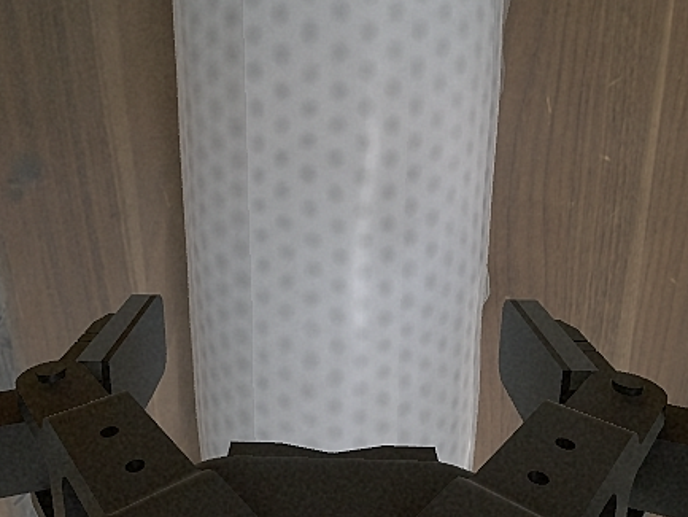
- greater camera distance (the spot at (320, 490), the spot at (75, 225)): The spot at (75, 225)
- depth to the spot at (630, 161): 13.1 inches
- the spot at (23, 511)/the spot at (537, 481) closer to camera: The spot at (537, 481)
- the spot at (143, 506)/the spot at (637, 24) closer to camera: The spot at (143, 506)
